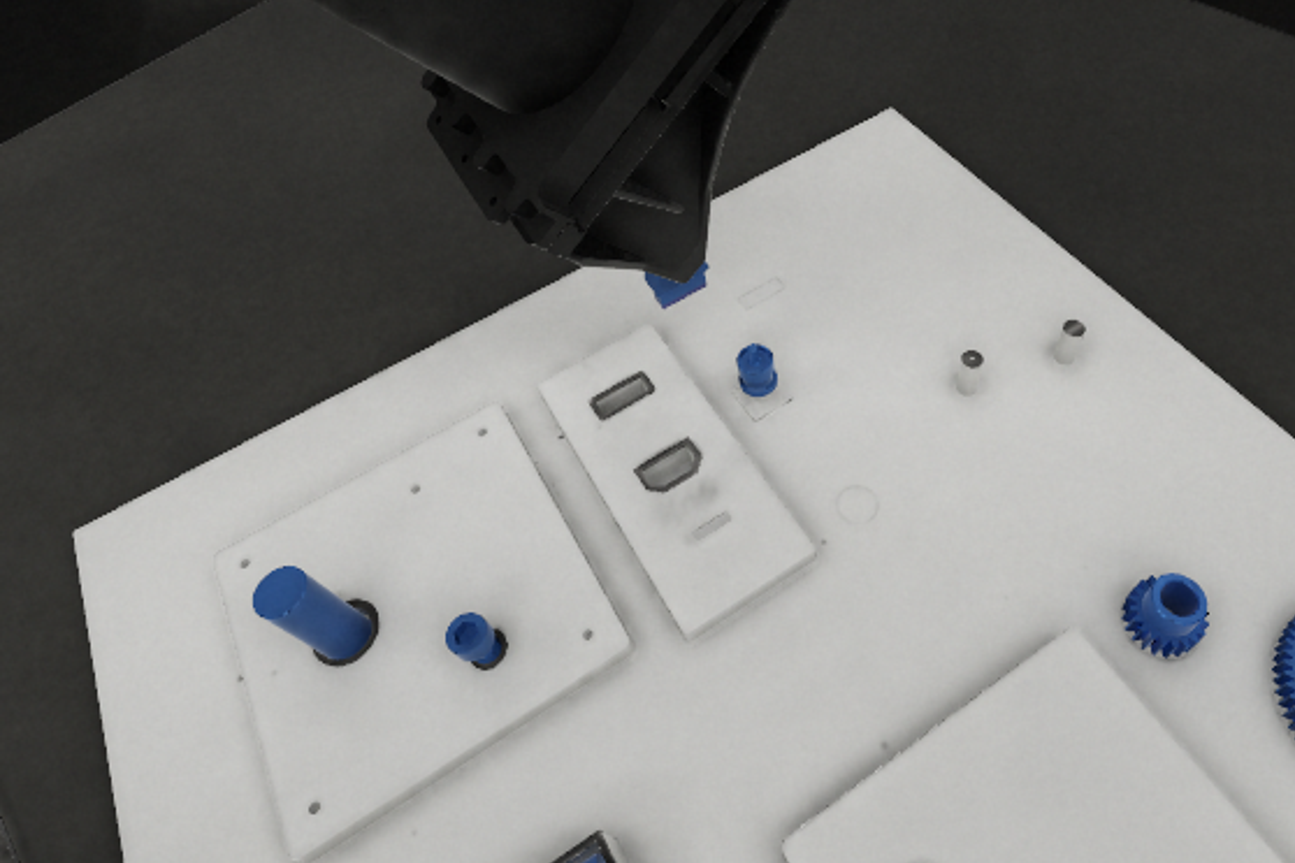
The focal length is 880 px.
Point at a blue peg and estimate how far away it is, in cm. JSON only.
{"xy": [284, 592], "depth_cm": 25.5}
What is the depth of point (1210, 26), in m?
0.448
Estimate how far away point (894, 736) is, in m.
0.262
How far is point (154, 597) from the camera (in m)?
0.313
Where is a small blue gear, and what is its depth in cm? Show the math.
Pixel: (1180, 611)
Edges: (1126, 621), (1206, 610)
Size in the image = sqrt((1206 - 1126)**2 + (621 - 610)**2) = 81 px
True size ~ 2.3 cm
Distance from the camera = focal length * true size / size in the image = 880 * 2.3 / 81 = 25.0 cm
